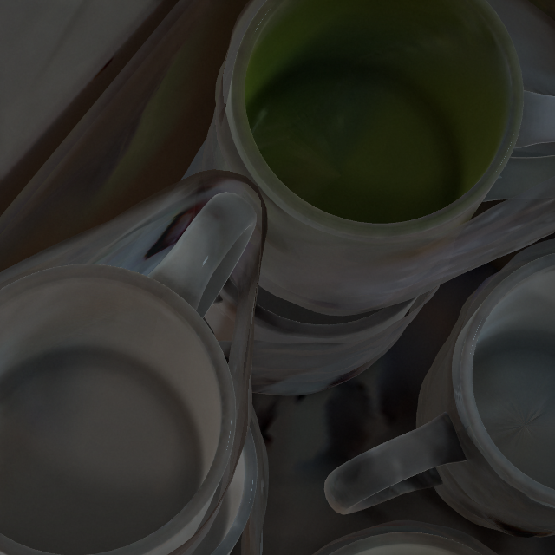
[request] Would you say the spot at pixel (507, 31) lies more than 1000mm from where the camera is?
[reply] no
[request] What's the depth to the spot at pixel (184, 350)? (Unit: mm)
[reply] about 537mm
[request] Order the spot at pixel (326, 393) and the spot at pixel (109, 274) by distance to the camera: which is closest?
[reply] the spot at pixel (109, 274)
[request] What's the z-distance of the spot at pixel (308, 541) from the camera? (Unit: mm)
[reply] about 702mm
